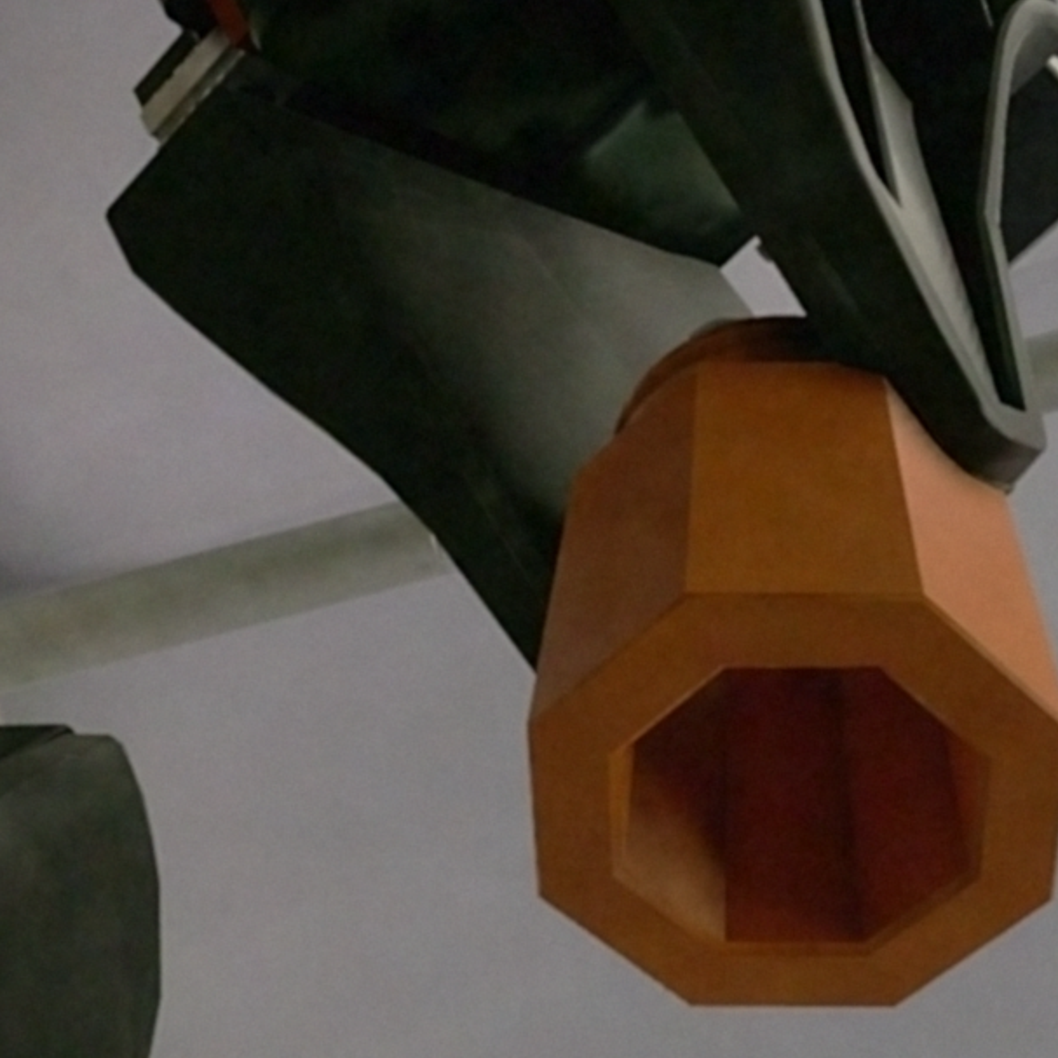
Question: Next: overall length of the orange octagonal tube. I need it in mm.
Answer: 52 mm

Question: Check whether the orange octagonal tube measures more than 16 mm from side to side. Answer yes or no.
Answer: Yes

